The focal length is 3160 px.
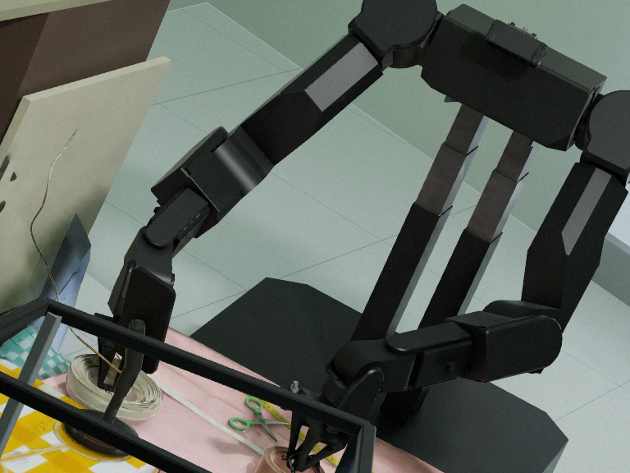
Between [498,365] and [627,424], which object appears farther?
[627,424]

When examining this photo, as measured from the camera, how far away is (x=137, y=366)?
14.598ft

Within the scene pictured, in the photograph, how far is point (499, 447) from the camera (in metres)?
5.314

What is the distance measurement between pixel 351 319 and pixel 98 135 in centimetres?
64.3

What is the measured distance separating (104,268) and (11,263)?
0.789 m

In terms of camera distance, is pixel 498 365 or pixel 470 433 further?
pixel 470 433

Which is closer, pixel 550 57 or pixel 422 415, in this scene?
pixel 550 57

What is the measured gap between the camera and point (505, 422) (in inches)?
213.36

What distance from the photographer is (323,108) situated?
16.181ft

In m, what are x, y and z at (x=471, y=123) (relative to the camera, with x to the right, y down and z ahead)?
(0.252, -0.182, 5.089)

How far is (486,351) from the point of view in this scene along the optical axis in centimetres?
470.7

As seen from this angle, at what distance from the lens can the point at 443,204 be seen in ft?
16.848

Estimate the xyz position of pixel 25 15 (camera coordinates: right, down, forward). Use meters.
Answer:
(-0.440, -0.336, 4.797)

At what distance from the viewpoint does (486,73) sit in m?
4.925

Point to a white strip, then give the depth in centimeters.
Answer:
[159,383], 485.1 centimeters

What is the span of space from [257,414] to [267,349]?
1.327 feet

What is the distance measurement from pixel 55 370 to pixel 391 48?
2.640 feet

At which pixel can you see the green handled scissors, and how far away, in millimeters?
(263, 421), 4877 millimeters

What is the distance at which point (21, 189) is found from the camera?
16.572 feet
